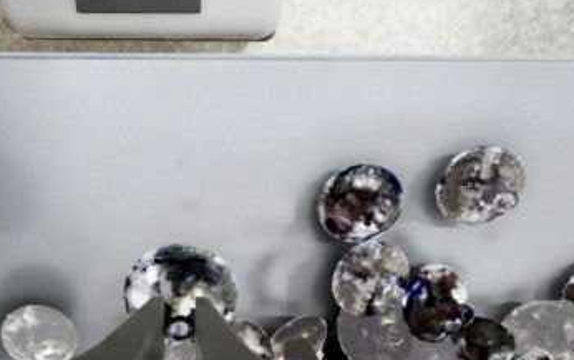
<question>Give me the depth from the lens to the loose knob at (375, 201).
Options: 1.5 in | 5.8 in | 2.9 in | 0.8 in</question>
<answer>5.8 in</answer>
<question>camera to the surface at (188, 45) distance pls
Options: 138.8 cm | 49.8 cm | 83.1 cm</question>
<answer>83.1 cm</answer>
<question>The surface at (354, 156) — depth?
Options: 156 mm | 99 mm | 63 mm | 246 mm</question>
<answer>156 mm</answer>
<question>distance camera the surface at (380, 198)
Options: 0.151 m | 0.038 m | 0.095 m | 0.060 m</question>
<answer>0.151 m</answer>
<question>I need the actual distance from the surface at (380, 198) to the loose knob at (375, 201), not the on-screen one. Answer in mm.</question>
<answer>4 mm</answer>
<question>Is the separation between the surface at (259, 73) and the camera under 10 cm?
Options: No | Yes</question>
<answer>No</answer>
